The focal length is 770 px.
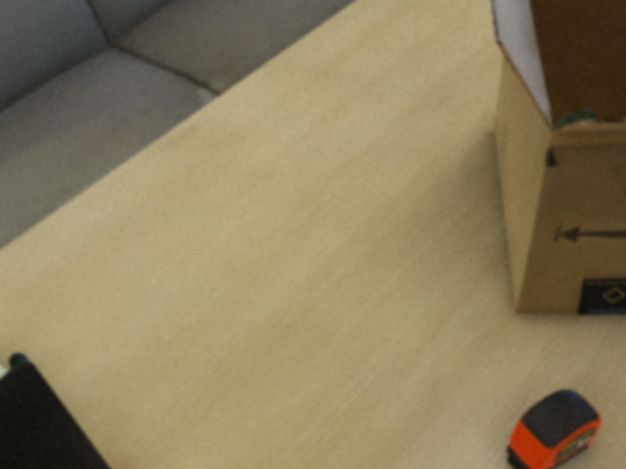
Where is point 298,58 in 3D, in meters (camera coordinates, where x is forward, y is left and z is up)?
(1.204, 0.023, 0.278)

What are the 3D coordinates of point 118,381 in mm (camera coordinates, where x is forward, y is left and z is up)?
(827, 208, -157)

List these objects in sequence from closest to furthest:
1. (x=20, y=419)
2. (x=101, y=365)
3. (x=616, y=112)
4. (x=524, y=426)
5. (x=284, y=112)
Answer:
1. (x=20, y=419)
2. (x=524, y=426)
3. (x=101, y=365)
4. (x=616, y=112)
5. (x=284, y=112)

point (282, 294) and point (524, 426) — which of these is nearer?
point (524, 426)

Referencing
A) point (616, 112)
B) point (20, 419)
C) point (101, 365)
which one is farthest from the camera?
point (616, 112)

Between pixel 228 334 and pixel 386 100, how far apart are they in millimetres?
449

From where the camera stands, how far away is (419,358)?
0.815 m

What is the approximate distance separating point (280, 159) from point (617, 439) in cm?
54.4

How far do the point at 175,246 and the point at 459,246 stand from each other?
346 millimetres

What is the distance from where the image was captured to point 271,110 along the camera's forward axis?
112.0 cm

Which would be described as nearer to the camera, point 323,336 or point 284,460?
point 284,460

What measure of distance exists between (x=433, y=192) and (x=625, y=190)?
0.317m

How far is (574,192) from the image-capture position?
69.4cm

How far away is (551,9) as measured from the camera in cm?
92.2

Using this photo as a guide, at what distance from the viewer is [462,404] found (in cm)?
77.4

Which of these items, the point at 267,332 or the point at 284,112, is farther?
the point at 284,112

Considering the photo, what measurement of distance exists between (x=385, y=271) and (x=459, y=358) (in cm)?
14.1

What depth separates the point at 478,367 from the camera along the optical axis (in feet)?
2.629

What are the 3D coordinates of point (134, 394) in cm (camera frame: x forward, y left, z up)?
(81.5, 18.8, -16.8)

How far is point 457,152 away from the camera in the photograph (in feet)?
3.366

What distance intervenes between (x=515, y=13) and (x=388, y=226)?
330 millimetres

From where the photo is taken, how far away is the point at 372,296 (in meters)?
0.875

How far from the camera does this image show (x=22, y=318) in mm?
897
